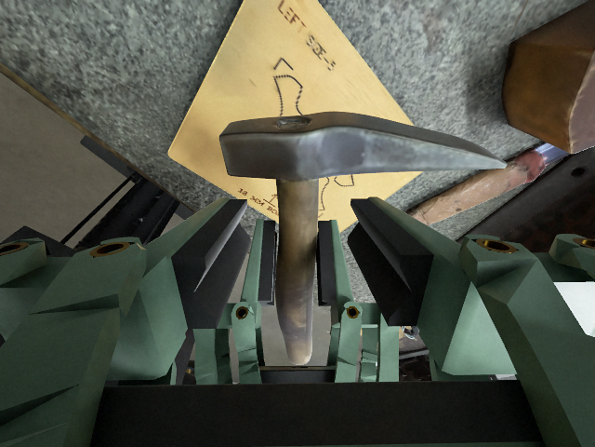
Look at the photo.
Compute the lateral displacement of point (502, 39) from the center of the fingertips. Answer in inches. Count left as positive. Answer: -6.2
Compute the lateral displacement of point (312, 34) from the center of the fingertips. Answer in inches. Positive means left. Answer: -0.4
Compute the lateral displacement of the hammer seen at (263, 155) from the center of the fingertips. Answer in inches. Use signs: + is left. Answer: 0.6
